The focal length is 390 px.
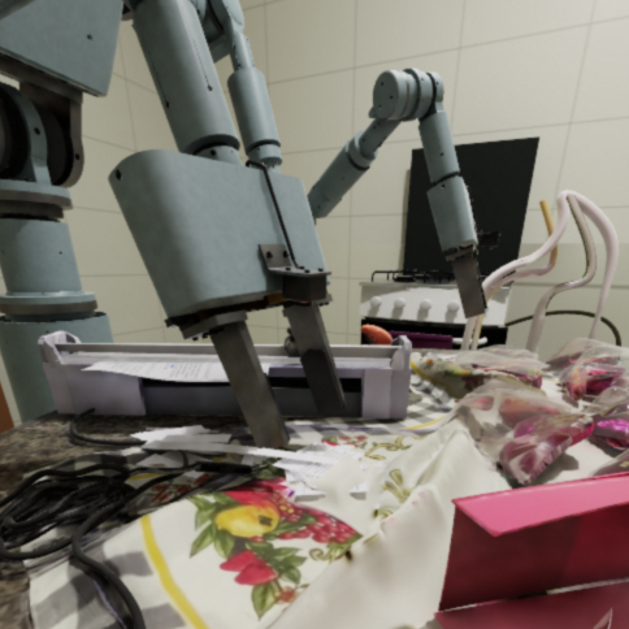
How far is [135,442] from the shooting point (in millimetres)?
348

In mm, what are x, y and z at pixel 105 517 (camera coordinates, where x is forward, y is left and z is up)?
(223, 131, -133)

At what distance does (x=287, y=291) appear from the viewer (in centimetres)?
28.8

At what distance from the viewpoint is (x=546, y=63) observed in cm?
180.2

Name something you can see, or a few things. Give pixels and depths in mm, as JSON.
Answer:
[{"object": "coiled black cord", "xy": [16, 494], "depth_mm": 227}]

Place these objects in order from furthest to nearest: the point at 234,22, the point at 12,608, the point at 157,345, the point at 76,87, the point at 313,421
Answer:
the point at 234,22, the point at 76,87, the point at 157,345, the point at 313,421, the point at 12,608

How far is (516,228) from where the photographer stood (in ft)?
5.870

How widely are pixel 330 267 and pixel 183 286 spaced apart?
2019 millimetres

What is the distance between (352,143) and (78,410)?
1.896 ft

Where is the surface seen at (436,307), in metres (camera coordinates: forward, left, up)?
(1.377, -0.414, -0.034)

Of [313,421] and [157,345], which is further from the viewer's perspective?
[157,345]

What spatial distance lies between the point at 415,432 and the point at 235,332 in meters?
0.219

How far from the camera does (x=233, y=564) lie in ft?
0.624

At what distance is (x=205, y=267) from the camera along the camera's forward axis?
25.5 centimetres

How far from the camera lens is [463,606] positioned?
6.05 inches

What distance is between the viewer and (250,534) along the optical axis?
21.6 centimetres

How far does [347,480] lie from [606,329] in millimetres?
1873

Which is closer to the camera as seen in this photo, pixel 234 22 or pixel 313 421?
pixel 313 421
